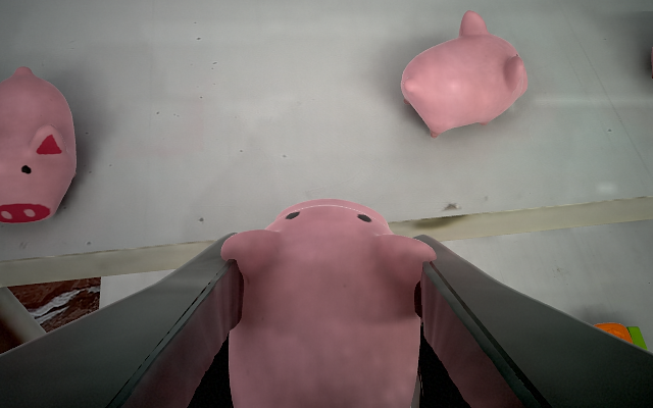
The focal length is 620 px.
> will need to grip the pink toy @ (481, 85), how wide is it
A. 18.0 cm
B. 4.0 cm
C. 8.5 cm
B
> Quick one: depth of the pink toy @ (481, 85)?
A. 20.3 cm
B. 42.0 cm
A
